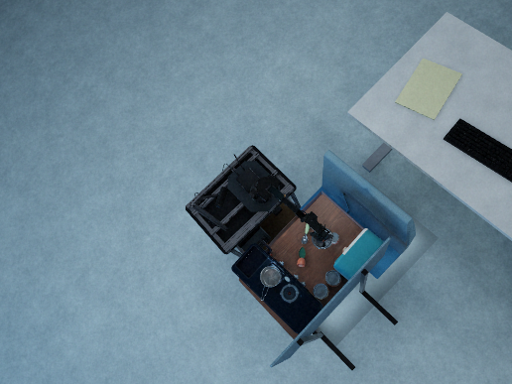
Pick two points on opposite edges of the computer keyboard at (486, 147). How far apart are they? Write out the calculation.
Physical size ≈ 13.0 cm
Edges: (479, 161), (493, 138)
Apparent size = √((493 - 479)² + (161 - 138)²) = 27 px
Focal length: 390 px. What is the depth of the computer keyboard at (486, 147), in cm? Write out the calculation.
Distance from the camera = focal length × physical size / apparent size = 390 × 13.0 / 27 = 187.8 cm
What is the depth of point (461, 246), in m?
2.405
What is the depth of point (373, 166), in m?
2.607
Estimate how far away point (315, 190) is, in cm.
267.7
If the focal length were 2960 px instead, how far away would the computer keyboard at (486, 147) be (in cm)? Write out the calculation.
Distance from the camera = focal length × physical size / apparent size = 2960 × 13.0 / 27 = 1425.2 cm
